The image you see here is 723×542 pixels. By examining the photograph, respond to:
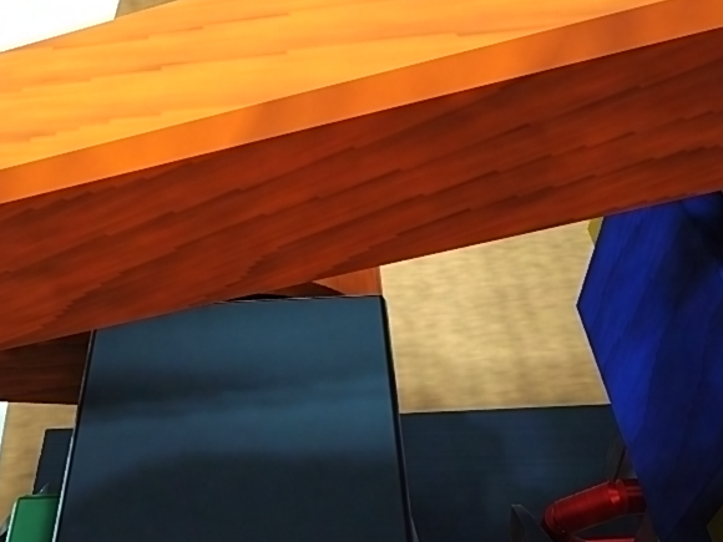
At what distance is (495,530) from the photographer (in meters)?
0.14

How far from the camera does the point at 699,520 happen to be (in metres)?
0.08

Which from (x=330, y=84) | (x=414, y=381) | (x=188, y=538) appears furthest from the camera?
(x=414, y=381)

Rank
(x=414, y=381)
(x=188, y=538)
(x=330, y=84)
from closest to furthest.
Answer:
(x=330, y=84)
(x=188, y=538)
(x=414, y=381)

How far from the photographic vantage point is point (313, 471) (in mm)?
76

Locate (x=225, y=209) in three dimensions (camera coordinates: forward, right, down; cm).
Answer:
(5.2, -0.9, -0.4)

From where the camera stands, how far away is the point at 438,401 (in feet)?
0.51

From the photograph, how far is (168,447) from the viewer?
77mm

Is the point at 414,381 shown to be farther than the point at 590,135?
Yes

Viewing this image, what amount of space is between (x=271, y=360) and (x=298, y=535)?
1.8cm

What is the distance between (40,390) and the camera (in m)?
0.10

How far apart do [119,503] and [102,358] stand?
0.052 feet

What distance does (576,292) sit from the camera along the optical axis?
0.17m

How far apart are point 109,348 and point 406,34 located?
5.1 centimetres

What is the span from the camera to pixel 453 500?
0.14 m

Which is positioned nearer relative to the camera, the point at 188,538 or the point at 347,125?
the point at 347,125

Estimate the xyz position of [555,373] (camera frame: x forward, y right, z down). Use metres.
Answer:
(0.160, 0.037, 0.019)

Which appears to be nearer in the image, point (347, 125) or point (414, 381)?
point (347, 125)

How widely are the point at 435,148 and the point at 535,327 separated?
122mm

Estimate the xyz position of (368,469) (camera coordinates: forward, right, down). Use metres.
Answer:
(0.076, 0.001, 0.018)

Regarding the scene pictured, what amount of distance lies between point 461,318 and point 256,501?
0.10m

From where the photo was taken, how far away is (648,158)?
0.167 feet
